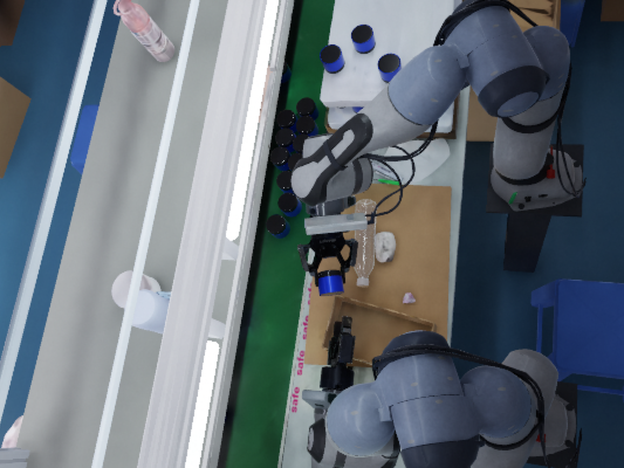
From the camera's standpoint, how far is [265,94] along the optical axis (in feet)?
4.59

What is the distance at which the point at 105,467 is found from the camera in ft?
4.04

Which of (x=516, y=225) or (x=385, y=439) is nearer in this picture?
(x=385, y=439)

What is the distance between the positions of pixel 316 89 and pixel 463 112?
0.46 meters

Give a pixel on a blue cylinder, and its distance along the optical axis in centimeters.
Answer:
(336, 57), 160.7 centimeters

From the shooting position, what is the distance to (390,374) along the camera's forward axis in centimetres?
93.3

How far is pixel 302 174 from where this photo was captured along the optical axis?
1230 millimetres

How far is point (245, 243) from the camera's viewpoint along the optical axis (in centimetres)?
130.1

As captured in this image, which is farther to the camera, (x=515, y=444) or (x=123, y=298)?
(x=123, y=298)

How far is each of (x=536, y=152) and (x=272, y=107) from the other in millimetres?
580

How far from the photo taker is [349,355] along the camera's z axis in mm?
1332

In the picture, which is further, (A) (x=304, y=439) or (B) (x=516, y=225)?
(B) (x=516, y=225)

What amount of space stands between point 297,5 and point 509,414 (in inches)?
60.67

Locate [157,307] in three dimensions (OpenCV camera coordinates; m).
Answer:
(-0.275, 0.130, 1.079)

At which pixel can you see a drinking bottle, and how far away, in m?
[129,15], 1.331 m

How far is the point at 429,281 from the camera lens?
5.342 feet

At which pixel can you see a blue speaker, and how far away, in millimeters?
(328,280), 1426 millimeters

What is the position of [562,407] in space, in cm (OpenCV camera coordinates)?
(56.4, 39.2, 140.4)

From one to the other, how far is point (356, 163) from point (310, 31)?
2.858 feet

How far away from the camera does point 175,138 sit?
1.42m
